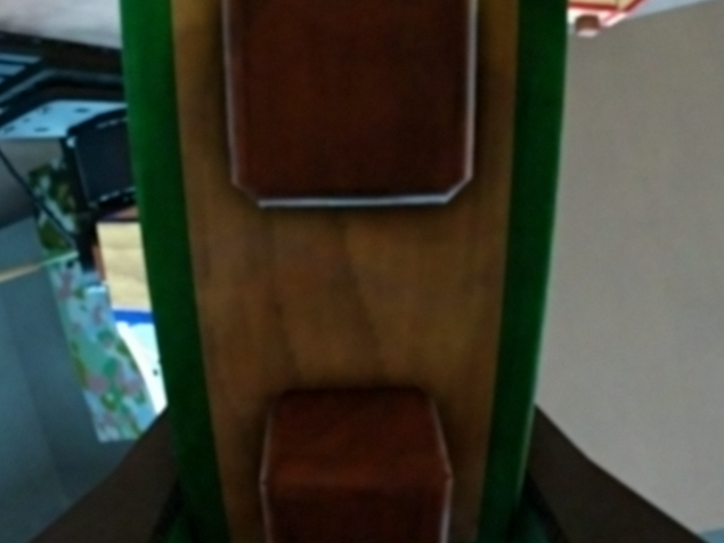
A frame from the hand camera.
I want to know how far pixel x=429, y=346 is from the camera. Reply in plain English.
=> The z-distance from the camera to pixel x=429, y=346 is 54 mm.
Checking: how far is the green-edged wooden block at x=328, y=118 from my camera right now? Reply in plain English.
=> The green-edged wooden block at x=328, y=118 lies at roughly 36 mm from the camera.
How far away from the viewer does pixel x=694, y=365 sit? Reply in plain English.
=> The camera is separated from pixel x=694, y=365 by 890 mm.
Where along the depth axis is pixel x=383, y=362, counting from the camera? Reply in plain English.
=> Relative to the camera, pixel x=383, y=362 sits at a depth of 55 mm.
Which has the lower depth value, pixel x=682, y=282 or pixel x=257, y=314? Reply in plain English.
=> Between pixel x=682, y=282 and pixel x=257, y=314, the one more in the foreground is pixel x=257, y=314.
